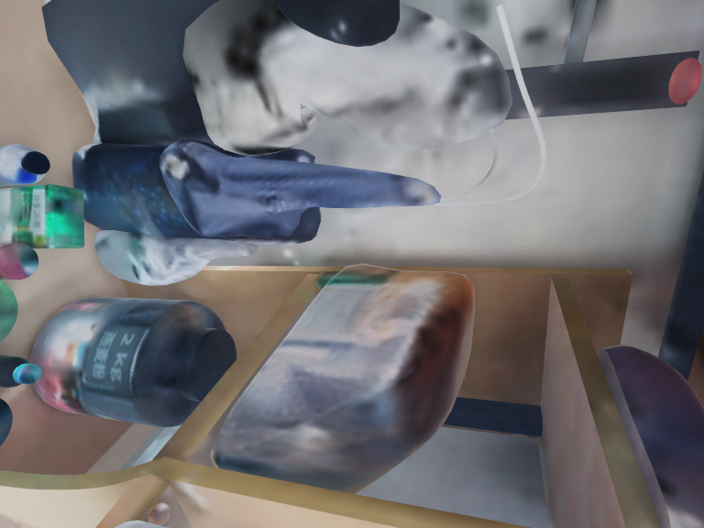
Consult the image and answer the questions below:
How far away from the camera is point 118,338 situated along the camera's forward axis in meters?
0.609

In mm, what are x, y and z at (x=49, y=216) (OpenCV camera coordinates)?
(-416, -65, 551)

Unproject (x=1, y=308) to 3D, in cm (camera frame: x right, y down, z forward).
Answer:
(-41.2, 5.2, 47.3)

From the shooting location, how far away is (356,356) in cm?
42.7

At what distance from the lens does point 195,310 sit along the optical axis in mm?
671

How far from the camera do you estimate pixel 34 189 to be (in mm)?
558

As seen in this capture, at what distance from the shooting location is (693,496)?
24.1 centimetres

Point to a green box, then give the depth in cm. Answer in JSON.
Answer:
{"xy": [41, 222], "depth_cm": 55.5}

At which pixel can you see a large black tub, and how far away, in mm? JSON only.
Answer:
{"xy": [97, 344], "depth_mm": 617}

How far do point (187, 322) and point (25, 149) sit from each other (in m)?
0.328

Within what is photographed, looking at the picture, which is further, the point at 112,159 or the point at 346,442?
the point at 112,159

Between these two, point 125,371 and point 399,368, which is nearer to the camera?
point 399,368

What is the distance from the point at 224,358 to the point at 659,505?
0.604 meters

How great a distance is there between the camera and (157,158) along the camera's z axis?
1.970 ft

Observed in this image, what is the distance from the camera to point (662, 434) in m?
0.281

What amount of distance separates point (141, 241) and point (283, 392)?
43.7 centimetres

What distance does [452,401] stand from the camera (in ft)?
1.632

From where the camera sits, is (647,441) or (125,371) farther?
(125,371)

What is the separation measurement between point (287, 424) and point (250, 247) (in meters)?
0.330
